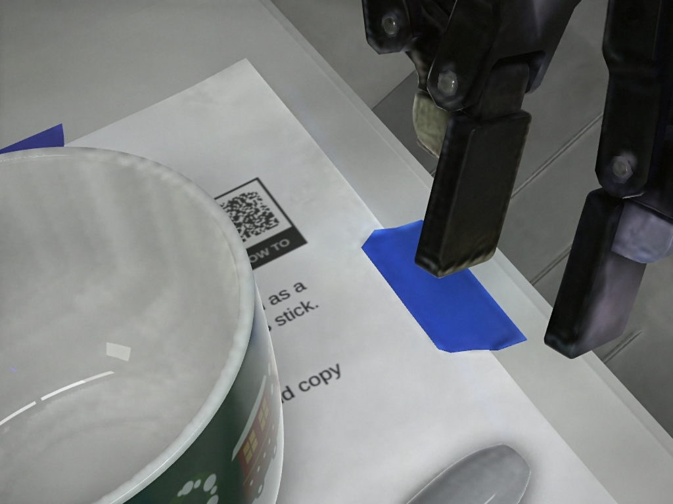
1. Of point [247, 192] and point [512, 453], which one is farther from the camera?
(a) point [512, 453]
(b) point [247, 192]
b
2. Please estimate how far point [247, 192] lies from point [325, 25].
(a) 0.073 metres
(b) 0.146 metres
b
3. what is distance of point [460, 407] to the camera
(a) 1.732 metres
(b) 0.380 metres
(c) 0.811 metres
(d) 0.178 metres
b
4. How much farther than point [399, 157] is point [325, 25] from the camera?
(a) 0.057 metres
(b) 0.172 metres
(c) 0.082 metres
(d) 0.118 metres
d
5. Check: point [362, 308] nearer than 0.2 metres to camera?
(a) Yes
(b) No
b
